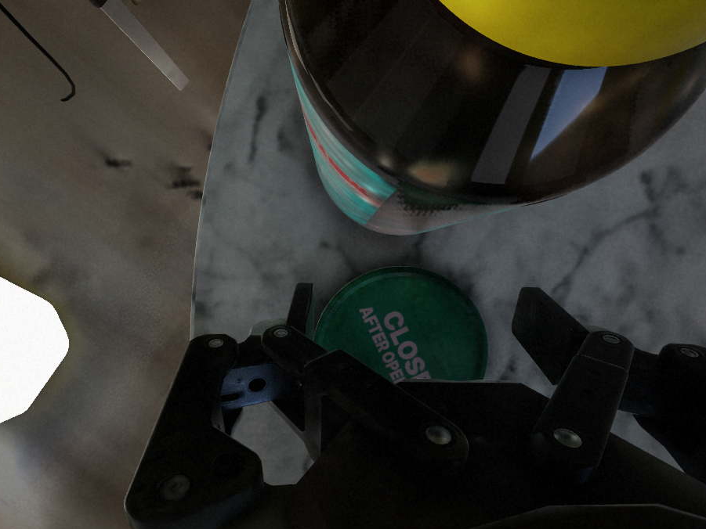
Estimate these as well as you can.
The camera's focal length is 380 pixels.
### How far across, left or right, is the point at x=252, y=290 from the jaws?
left 0.075 meters

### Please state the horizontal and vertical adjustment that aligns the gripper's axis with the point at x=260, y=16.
left 0.069 meters / up 0.112 meters

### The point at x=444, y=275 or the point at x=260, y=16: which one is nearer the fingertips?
the point at x=444, y=275

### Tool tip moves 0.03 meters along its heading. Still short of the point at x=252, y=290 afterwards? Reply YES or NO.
NO

